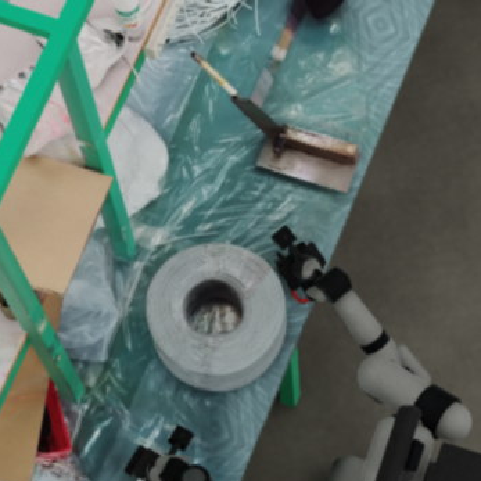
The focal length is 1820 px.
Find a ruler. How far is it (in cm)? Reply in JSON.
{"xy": [290, 33], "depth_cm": 439.6}
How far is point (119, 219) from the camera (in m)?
3.985
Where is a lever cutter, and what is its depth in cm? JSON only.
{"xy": [323, 165], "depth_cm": 426.3}
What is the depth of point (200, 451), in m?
4.056
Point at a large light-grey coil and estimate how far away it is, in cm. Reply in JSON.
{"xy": [180, 351], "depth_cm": 399.8}
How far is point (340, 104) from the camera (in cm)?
432.1
